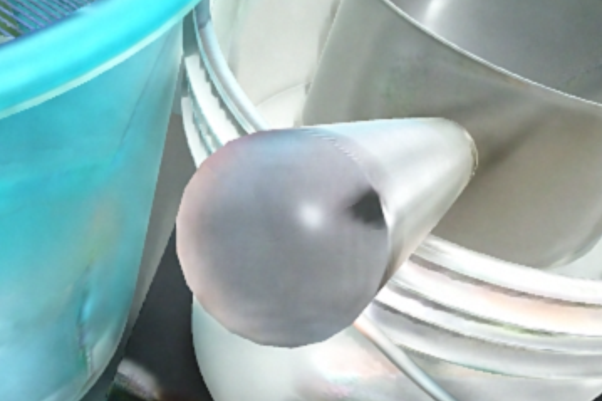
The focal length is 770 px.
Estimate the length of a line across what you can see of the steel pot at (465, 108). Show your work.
Real span ≈ 13.1 cm
Opposite edges: (310, 85), (563, 266)
Span in the image = √((563 − 310)² + (266 − 85)²) = 311 px
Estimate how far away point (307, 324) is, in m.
0.109
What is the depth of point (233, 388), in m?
0.383
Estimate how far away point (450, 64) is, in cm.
27.4
